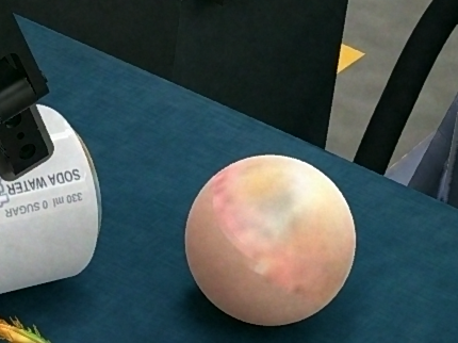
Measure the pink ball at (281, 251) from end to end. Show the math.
Physical size ≈ 6.2 cm
Endpoints: (209, 180), (330, 300)
Size in pixels = √((330 − 209)² + (300 − 180)²) = 170 px
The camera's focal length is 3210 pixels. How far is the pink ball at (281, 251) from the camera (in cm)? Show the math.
Distance = focal length × physical size / size in pixels = 3210 × 6.2 / 170 = 117.1 cm
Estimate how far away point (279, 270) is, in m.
1.165
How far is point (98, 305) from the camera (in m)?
1.203
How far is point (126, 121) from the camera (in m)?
1.312
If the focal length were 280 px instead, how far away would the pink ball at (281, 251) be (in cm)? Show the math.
Distance = focal length × physical size / size in pixels = 280 × 6.2 / 170 = 10.2 cm
